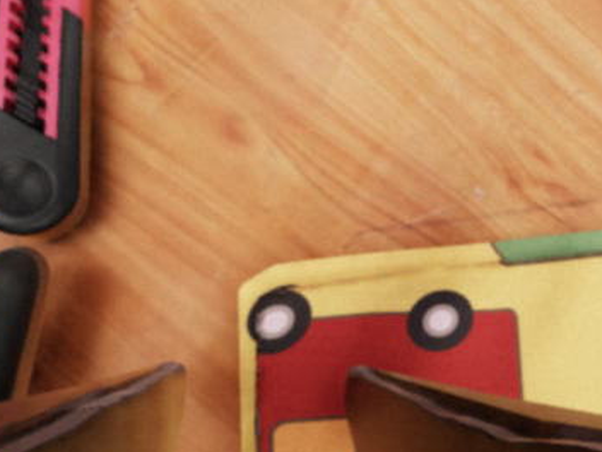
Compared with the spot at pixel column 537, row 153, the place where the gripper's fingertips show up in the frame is lower.
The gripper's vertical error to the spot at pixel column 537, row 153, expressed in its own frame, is 0.028 m up.
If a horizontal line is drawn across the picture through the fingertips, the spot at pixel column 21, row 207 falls above it.
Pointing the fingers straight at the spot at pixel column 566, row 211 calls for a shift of 0.105 m right and 0.011 m up.
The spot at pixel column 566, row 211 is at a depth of 0.130 m.
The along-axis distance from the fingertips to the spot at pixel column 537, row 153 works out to 0.064 m.
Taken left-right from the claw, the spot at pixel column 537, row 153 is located 0.096 m right.
